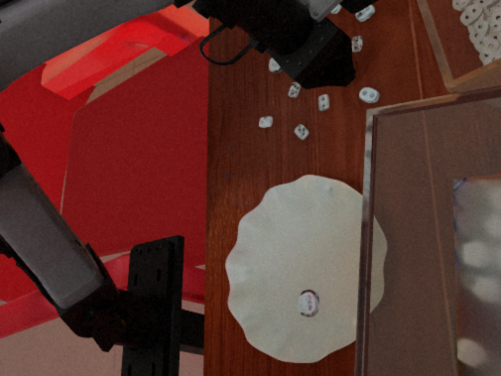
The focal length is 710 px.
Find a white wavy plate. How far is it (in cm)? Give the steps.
Location: (263, 278)
Edges: (287, 362), (296, 180)
Apparent size = √((296 - 287)² + (362 - 180)²) = 182 px
Real size ≈ 18.7 cm
Distance from the camera = focal length · real size / apparent size = 710 · 18.7 / 182 = 73.0 cm
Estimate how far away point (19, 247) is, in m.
0.669
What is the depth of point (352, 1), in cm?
69.0
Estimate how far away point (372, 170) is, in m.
0.565
